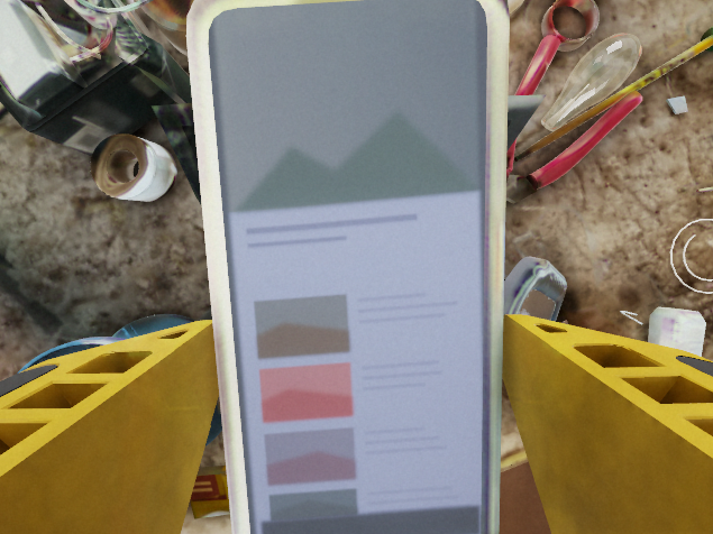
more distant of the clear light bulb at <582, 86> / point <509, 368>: The clear light bulb at <582, 86>
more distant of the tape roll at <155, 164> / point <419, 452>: The tape roll at <155, 164>
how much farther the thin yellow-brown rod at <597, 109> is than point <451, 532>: 17.8 centimeters
